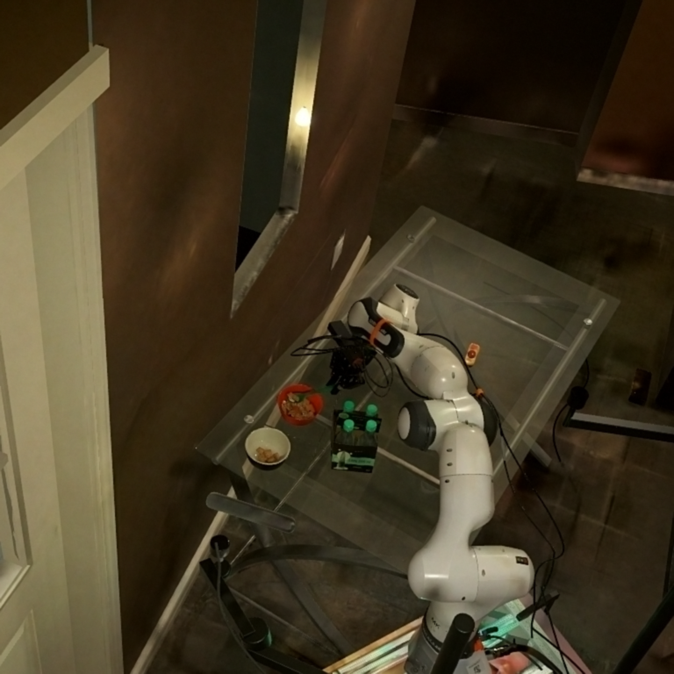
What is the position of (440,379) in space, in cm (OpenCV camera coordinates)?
(22.3, 9.1, 226.0)

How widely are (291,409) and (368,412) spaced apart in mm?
260

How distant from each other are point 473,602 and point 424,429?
363mm

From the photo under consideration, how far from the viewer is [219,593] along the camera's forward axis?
195.7 cm

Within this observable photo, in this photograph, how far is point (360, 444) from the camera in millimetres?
2635

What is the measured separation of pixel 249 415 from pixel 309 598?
59.4cm

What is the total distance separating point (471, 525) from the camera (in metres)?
2.097

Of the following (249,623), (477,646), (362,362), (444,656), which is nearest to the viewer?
(444,656)

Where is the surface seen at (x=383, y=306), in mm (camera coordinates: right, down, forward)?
(114, -73, 2554)

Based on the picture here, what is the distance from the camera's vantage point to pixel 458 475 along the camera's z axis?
2124mm

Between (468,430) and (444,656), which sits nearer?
(444,656)

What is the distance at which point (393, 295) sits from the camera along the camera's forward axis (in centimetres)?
261.6

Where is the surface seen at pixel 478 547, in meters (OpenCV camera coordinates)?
(0.285, 0.423, 2.122)

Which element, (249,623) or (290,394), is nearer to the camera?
(249,623)

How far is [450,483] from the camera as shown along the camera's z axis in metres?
2.129

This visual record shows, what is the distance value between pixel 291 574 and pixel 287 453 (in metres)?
0.484

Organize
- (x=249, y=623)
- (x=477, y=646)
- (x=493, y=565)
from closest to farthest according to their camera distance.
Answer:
(x=249, y=623), (x=493, y=565), (x=477, y=646)

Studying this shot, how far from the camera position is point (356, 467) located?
2.681 meters

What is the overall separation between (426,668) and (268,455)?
26.76 inches

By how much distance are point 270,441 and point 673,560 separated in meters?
1.040

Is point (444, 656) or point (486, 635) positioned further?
point (486, 635)

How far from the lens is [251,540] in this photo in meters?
3.328

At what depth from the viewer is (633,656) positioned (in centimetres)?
218.5
